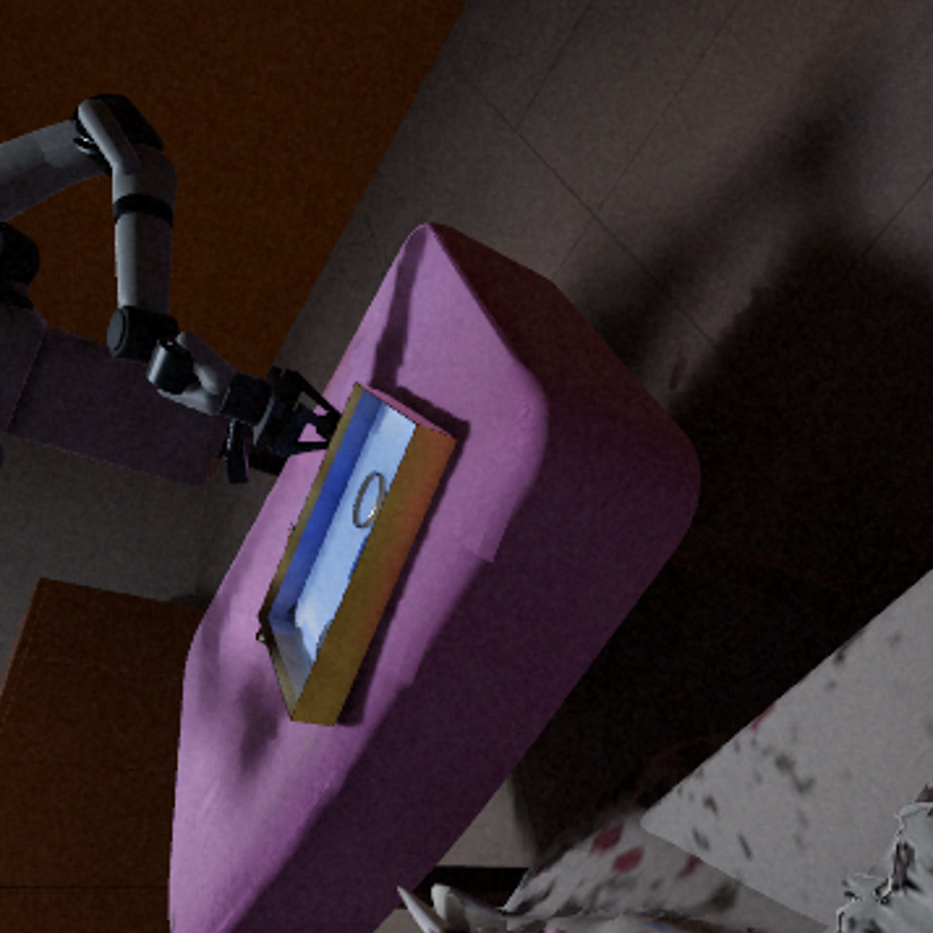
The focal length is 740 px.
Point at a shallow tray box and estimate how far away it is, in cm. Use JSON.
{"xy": [320, 560], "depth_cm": 89.6}
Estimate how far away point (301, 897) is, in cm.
81.8
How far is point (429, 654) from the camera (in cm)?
67.7
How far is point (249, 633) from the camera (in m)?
1.035
